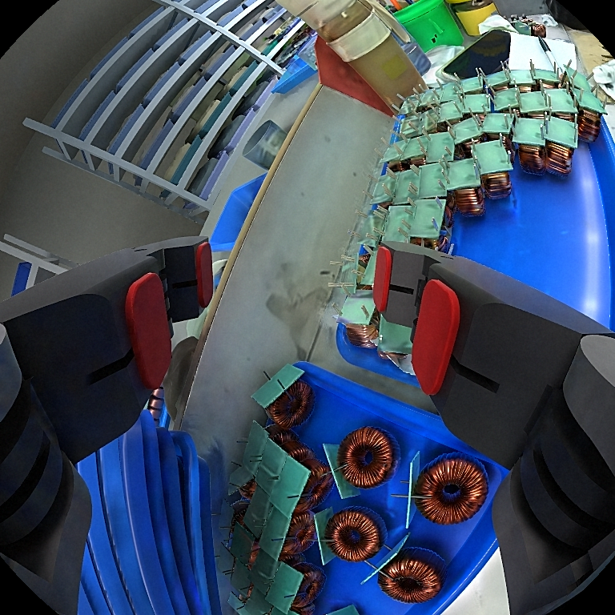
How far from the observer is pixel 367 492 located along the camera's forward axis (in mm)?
191

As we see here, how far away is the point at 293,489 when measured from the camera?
18.4cm

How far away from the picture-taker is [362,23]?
176 mm

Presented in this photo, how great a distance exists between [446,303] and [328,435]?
21.4 centimetres

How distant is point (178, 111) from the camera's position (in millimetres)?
1285

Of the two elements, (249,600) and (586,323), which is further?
(249,600)

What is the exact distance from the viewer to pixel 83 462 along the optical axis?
0.090 meters

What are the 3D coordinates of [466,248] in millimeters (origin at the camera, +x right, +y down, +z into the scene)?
(134, -50, 199)

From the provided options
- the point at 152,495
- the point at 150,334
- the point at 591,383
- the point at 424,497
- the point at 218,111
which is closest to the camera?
the point at 591,383

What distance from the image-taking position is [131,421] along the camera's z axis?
6.1 centimetres

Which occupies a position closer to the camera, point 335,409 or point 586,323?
point 586,323

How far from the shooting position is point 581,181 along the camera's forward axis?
0.407ft

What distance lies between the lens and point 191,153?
56.31 inches

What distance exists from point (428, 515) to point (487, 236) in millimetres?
213

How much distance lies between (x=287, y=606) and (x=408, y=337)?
0.844ft

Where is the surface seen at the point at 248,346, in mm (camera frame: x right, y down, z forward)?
(-55, 36, 250)
